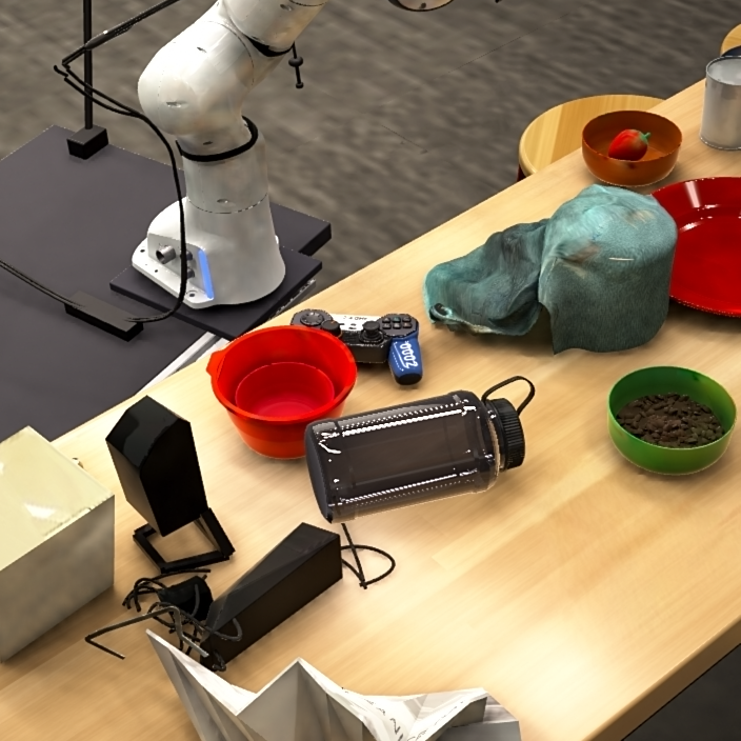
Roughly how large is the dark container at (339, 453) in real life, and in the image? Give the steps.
Physical size ~ 18.7 cm
Edges: (309, 476), (501, 433)
Size in pixels = sqrt((501 - 309)**2 + (476 - 433)**2) = 197 px
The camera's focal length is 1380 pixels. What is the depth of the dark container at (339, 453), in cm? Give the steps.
Distance = focal length * physical size / size in pixels = 1380 * 18.7 / 197 = 131.0 cm
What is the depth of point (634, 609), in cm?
121.4
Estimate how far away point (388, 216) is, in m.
3.334
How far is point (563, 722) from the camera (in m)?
1.135
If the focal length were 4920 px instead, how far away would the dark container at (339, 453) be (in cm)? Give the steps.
Distance = focal length * physical size / size in pixels = 4920 * 18.7 / 197 = 467.0 cm
